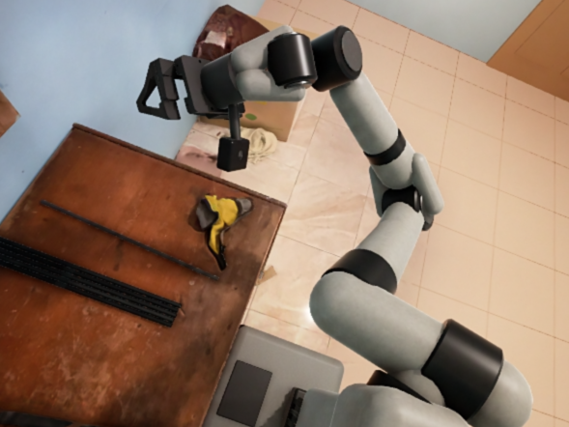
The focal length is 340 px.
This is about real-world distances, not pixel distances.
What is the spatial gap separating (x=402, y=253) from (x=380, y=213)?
153 mm

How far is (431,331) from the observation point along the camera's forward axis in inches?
13.99

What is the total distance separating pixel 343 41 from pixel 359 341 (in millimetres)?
350

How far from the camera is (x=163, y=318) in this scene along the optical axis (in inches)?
30.72

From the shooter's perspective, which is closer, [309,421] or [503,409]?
[503,409]

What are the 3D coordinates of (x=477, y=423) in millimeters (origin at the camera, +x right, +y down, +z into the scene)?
(196, 212, 326)

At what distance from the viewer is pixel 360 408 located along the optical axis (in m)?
0.323

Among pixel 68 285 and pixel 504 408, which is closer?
pixel 504 408

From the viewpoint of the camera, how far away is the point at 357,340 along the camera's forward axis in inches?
14.67

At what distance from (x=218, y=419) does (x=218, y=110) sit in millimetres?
1171

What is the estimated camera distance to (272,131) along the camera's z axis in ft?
6.399

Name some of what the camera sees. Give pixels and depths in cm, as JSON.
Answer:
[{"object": "black rod", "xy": [6, 257], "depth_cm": 78.0}]

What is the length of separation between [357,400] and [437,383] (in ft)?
0.270

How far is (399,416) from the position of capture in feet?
0.971

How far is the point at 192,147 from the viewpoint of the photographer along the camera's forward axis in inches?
71.91

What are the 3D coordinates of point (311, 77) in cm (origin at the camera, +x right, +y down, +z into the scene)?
(3.3, -16.1, 41.8)

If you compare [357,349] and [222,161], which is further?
[222,161]

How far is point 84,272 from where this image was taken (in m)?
0.795
